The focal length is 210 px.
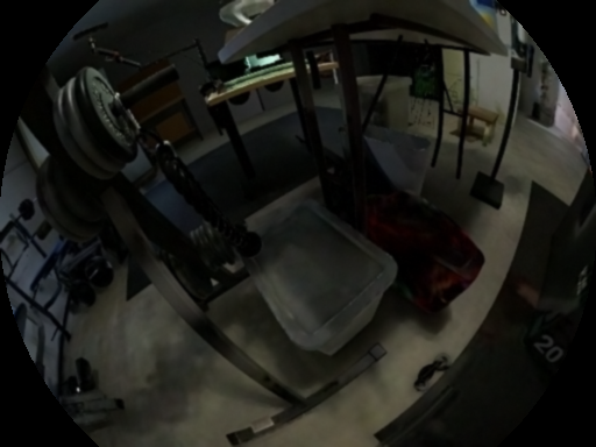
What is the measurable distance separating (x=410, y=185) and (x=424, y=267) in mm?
320

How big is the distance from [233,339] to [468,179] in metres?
1.61

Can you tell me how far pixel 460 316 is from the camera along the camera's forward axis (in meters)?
0.55

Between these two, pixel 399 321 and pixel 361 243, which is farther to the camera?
pixel 399 321

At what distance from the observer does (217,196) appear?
1544mm

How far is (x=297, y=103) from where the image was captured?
122.2cm

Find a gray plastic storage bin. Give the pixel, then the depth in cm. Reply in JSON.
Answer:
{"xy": [309, 284], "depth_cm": 42.8}

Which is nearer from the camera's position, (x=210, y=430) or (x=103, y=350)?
(x=210, y=430)

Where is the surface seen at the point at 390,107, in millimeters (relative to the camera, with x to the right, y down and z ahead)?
(416, -520, 759)

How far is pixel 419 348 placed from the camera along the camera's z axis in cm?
53.1

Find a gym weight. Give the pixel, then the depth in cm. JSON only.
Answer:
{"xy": [119, 129], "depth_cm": 17.8}

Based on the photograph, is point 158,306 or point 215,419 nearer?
point 215,419

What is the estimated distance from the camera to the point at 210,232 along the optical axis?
493mm

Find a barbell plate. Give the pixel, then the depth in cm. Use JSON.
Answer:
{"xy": [84, 143], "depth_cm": 12.0}

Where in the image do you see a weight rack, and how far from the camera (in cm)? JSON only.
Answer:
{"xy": [142, 213], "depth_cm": 30.1}

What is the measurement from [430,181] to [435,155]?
20.2 cm

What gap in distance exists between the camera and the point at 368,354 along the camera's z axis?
51.5 cm

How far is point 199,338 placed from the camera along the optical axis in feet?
2.46

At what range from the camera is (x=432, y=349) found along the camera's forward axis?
0.51 meters

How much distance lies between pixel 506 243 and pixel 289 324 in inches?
43.32

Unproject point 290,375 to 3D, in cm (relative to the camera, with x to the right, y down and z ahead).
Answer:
(-2.7, 53.2, 58.5)
